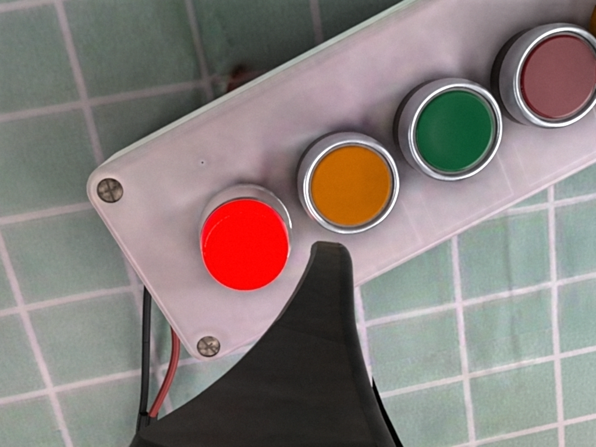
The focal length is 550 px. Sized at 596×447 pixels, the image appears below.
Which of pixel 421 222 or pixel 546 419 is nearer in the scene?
pixel 421 222

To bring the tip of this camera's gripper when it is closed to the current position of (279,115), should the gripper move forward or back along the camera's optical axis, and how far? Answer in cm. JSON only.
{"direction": "forward", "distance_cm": 3.9}

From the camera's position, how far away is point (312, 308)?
3.03 inches

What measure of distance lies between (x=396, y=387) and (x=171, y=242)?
142mm

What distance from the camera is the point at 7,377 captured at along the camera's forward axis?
0.744ft

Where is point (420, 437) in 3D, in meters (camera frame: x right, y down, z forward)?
(0.058, 0.101, 0.260)

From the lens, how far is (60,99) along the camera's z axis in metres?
0.201

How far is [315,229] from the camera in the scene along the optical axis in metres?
0.160

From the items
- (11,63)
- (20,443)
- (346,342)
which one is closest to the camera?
(346,342)

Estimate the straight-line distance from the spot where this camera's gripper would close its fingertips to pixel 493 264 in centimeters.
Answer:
13.6

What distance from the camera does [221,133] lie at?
15.0 centimetres

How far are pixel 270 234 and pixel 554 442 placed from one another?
0.214 m

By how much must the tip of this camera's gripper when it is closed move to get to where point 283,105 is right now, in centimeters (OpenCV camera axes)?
(-4.6, -4.3, 3.8)

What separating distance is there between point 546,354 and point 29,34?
25.3cm

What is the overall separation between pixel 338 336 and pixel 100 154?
0.165 meters

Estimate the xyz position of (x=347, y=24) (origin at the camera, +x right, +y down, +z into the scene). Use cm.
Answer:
(1.9, -7.4, 20.7)

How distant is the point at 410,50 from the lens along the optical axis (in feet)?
0.492

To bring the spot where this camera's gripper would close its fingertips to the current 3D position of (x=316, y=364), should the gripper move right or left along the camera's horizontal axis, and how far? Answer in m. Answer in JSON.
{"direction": "left", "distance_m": 0.040}

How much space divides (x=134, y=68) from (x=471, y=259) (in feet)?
0.515

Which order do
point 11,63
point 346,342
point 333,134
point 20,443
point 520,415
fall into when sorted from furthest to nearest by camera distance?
point 520,415 > point 20,443 > point 11,63 > point 333,134 > point 346,342

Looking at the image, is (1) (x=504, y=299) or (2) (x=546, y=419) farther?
(2) (x=546, y=419)

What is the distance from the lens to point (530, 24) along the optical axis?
0.499ft

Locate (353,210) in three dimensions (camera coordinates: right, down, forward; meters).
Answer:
(0.015, -0.003, 0.148)

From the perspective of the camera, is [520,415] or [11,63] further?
[520,415]

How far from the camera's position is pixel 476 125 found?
0.478 ft

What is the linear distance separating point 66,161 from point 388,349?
154 millimetres

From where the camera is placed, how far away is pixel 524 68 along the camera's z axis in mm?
143
